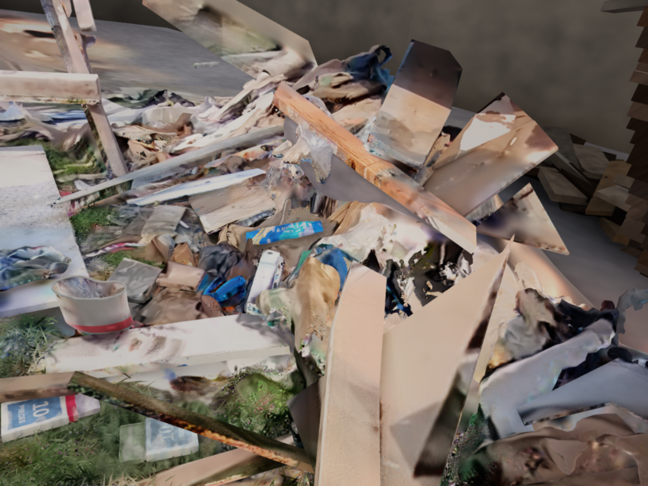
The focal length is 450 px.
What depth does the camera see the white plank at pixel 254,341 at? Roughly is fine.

around 0.65 m

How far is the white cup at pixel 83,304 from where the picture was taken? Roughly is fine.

around 0.63 m

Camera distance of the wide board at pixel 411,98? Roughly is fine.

around 0.97 m

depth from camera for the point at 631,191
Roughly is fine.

around 1.35 m

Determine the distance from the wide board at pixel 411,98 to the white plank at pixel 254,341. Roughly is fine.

around 0.63 m

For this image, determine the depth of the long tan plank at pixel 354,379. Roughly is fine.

around 0.54 m

